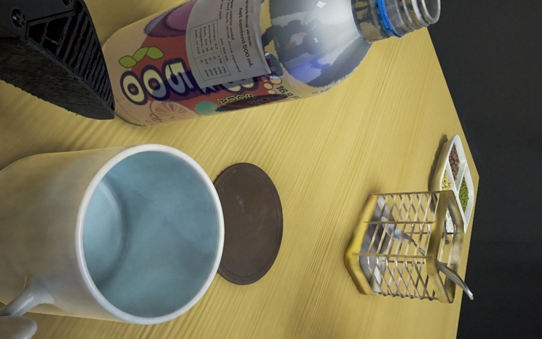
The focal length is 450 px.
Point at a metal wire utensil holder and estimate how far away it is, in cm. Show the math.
Pixel: (368, 262)
Endpoints: (350, 236), (462, 247)
Span in pixels = sqrt((462 - 350)^2 + (247 - 236)^2) = 113 px
Actual span ≈ 13.3 cm
Depth = focal length * actual span / span in pixels = 450 * 13.3 / 113 = 53.0 cm
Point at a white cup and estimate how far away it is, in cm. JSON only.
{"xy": [113, 224], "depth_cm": 27.1}
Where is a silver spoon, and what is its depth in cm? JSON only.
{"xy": [455, 278], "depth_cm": 41.5}
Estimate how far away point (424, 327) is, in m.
0.69
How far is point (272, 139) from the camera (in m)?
0.41
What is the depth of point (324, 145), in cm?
48.8
